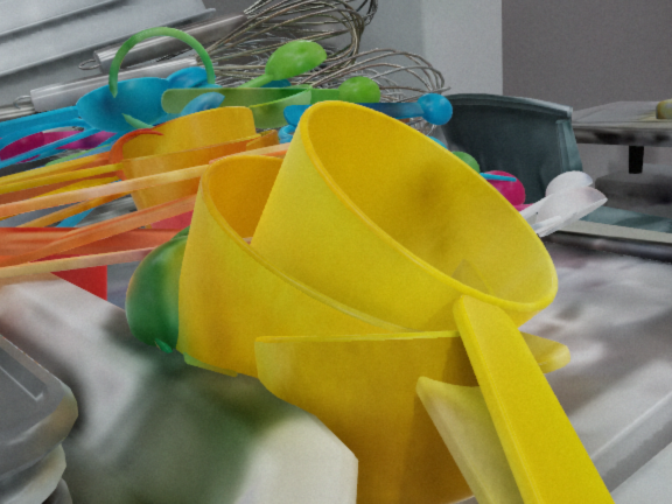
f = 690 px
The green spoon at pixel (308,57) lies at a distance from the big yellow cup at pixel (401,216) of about 19.7 centimetres.
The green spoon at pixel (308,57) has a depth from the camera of 36.5 centimetres.
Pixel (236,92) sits 33.5 centimetres from the camera.
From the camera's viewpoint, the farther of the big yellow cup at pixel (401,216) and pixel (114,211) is pixel (114,211).
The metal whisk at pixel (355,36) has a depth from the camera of 44.8 centimetres.
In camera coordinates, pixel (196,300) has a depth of 15.0 centimetres.
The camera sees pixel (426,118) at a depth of 38.1 centimetres.
